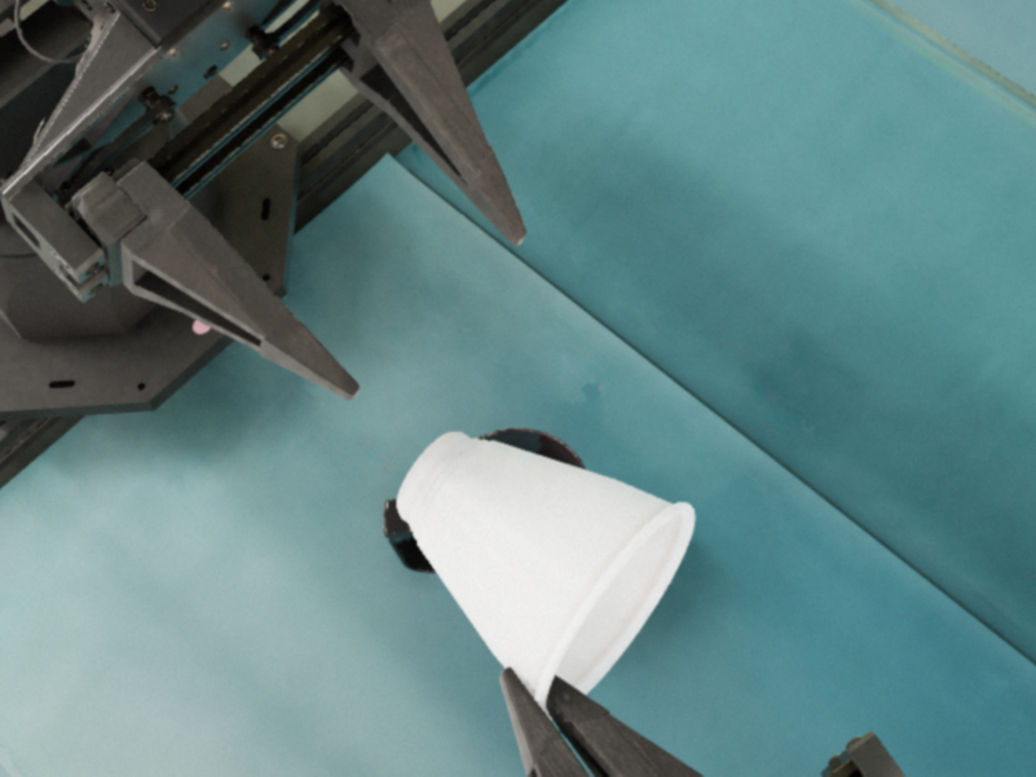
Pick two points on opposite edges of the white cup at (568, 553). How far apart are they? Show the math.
Real size: about 8.9 cm
Endpoints: (463, 433), (638, 632)
Size in pixels = sqrt((638 - 463)^2 + (632 - 433)^2) = 265 px
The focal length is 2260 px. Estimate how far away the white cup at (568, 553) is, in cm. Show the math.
Depth = focal length * real size / size in pixels = 2260 * 8.9 / 265 = 75.9 cm
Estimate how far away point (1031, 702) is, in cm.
96.5
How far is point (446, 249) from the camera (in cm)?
114.6
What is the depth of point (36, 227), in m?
0.664
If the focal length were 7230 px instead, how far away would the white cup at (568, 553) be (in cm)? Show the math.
Depth = focal length * real size / size in pixels = 7230 * 8.9 / 265 = 242.8 cm
